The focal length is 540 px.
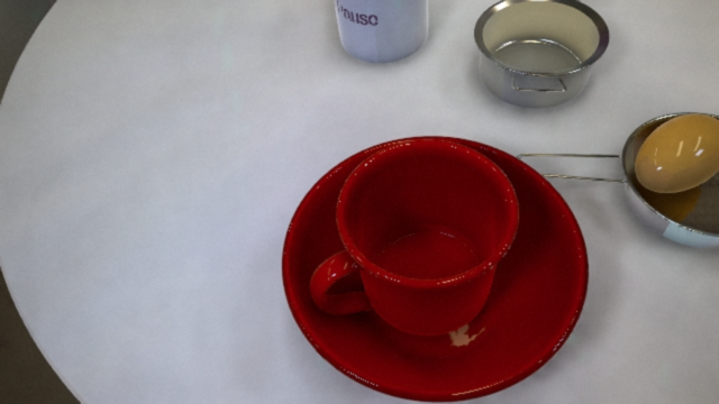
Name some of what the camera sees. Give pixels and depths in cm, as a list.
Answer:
- silver pot (535,66): 44.6 cm
- brown egg (667,163): 33.1 cm
- red container (429,209): 34.3 cm

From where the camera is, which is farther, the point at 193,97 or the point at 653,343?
the point at 193,97

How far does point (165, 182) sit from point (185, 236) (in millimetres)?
57

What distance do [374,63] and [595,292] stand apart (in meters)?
0.263

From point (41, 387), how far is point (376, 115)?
3.378 ft

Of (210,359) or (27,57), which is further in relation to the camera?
(27,57)

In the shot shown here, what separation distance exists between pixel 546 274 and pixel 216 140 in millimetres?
274

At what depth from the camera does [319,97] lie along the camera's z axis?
456 millimetres

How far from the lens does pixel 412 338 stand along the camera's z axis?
0.320m

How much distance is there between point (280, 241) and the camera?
0.374 m

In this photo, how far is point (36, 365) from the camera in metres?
1.122

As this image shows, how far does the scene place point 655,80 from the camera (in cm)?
42.5

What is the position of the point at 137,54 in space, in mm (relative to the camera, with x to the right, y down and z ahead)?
(-212, -141, 518)

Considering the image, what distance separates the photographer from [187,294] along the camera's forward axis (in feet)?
1.175

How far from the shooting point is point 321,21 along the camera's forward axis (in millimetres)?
517

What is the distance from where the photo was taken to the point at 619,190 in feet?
1.210

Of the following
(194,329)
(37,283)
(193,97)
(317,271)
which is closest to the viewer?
(317,271)

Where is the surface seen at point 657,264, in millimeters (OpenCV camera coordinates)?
(184, 38, 334)
